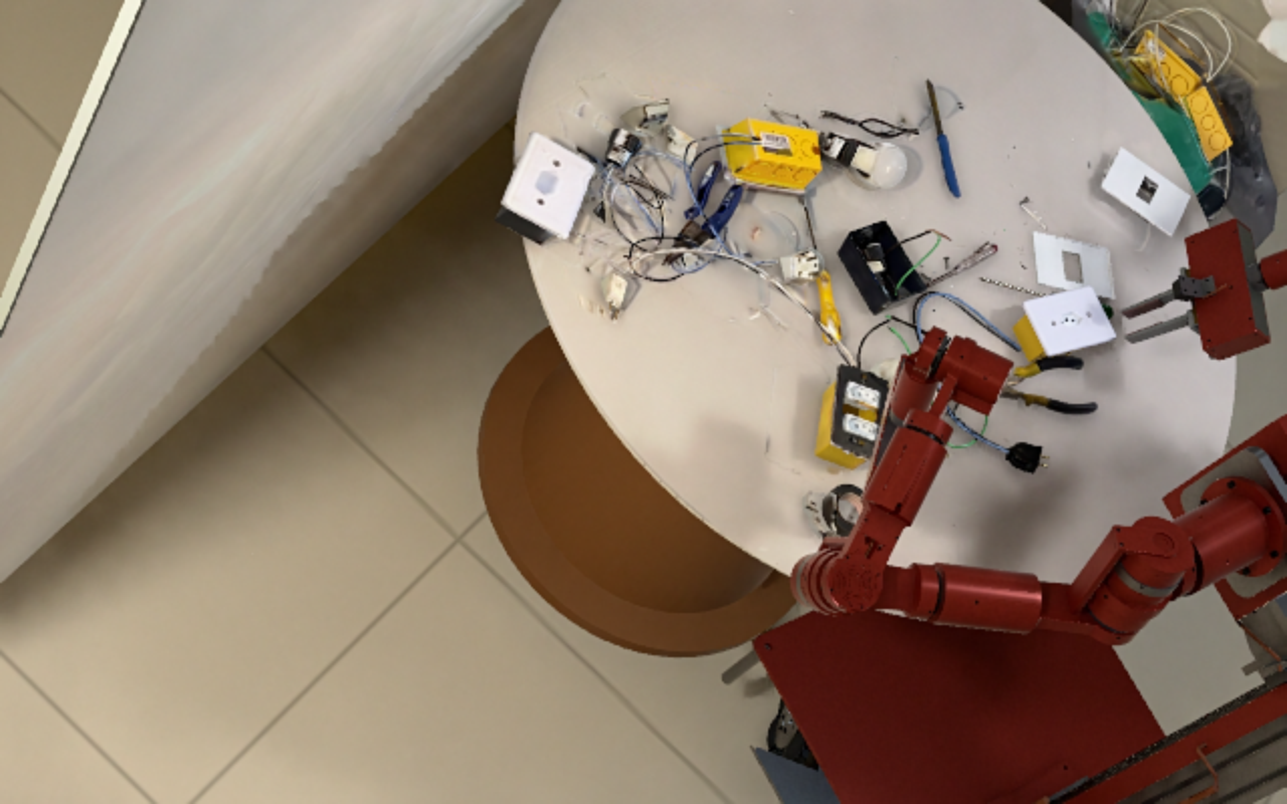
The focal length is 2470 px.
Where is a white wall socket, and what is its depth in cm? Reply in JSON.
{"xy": [1036, 332], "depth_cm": 316.7}
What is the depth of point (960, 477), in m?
3.082
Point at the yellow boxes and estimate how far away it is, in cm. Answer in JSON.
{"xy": [1199, 113], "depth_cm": 385.5}
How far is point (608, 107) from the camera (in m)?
3.107
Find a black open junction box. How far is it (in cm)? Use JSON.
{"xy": [885, 296], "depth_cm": 309.4}
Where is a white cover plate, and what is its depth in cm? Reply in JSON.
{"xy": [1125, 185], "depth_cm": 338.1}
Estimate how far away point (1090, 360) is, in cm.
325.7
